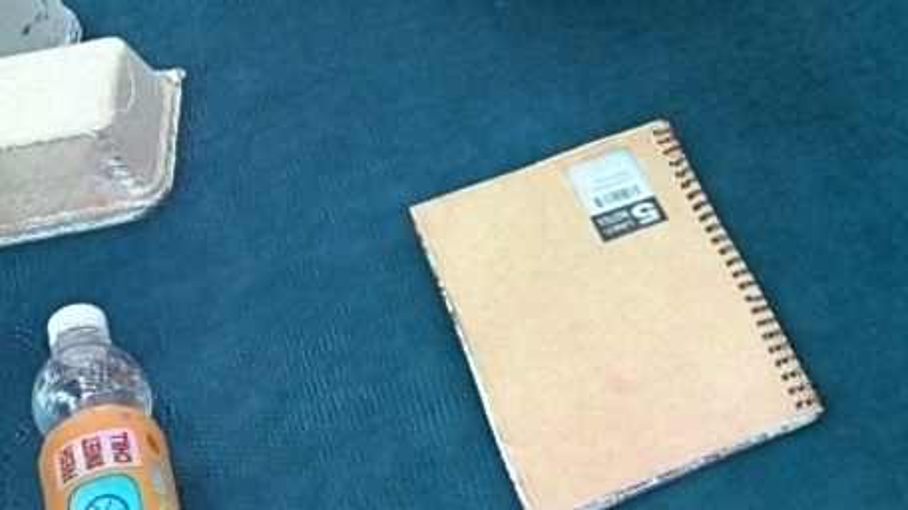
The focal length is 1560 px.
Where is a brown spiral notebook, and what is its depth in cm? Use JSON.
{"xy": [620, 357], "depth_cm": 77.5}
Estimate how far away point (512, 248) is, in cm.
82.6
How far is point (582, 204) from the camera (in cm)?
83.7
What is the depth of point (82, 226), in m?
0.917
